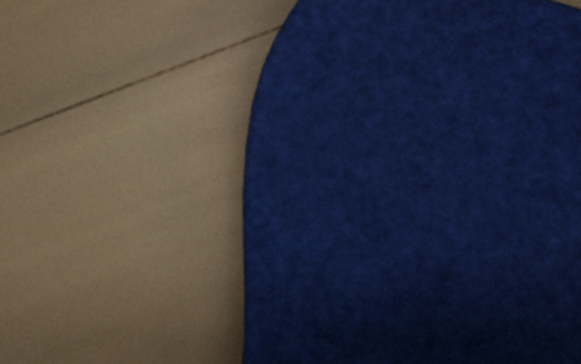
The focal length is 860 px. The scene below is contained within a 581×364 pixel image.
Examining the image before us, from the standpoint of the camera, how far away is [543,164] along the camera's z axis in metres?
0.135

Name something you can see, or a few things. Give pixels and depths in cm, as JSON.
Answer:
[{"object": "blue wavy block", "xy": [429, 233], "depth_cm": 13.7}]

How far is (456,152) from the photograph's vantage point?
137 mm

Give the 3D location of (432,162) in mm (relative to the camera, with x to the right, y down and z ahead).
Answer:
(23, -3, 137)

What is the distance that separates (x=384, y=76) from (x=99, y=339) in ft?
0.237

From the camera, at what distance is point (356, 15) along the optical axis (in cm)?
14.1

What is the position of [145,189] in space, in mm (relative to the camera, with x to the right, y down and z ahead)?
(-27, 1, 163)

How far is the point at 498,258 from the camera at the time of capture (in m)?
0.135

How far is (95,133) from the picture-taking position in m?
0.165

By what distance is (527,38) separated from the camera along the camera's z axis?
0.136 m

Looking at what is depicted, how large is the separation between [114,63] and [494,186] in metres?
0.076

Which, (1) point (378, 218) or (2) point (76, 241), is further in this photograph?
(2) point (76, 241)

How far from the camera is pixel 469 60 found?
137mm

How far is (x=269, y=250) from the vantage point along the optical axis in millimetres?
141

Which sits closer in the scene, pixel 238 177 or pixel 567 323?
pixel 567 323

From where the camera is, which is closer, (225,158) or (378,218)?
(378,218)

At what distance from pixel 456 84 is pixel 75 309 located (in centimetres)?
8.2

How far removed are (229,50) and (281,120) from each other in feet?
0.090
